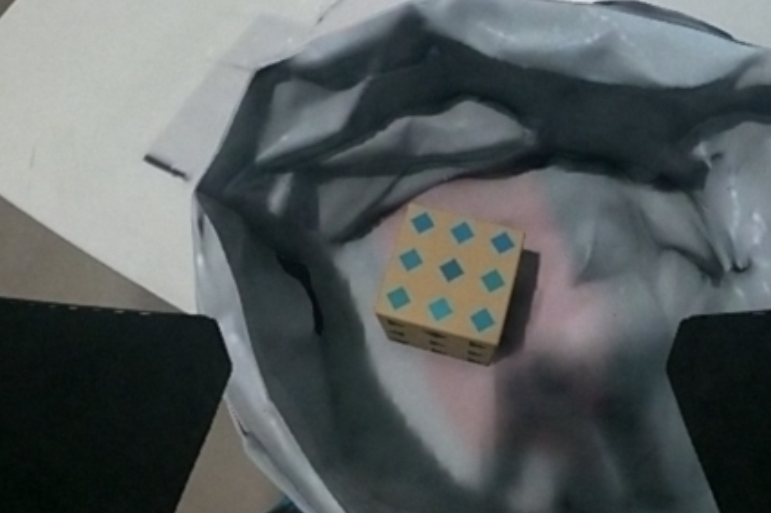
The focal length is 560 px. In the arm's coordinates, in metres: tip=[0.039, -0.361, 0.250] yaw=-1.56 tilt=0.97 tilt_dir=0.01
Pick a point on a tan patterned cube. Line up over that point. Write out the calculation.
Tan patterned cube: at (468, 302)
Spot straight below the gripper: (452, 428)
Gap right in the image ~ 0.008 m
Gap up in the image ~ 0.053 m
Image right, in the arm's axes = (cos(yaw), sin(yaw)) = (cos(-1.56), sin(-1.56)) = (0.011, -1.000)
Image up, in the arm's axes = (-sin(yaw), cos(yaw)) = (1.000, 0.011)
Move = gap right * image right + gap up * image up = 0.008 * (0.011, -1.000) + 0.053 * (1.000, 0.011) = (0.053, -0.007) m
Goal = tip + move = (0.039, -0.361) + (0.053, -0.007) = (0.092, -0.368) m
Distance to move = sqrt(0.053**2 + (-0.007)**2) = 0.053 m
Already lined up (within 0.02 m)? 0.053 >= 0.02, so no
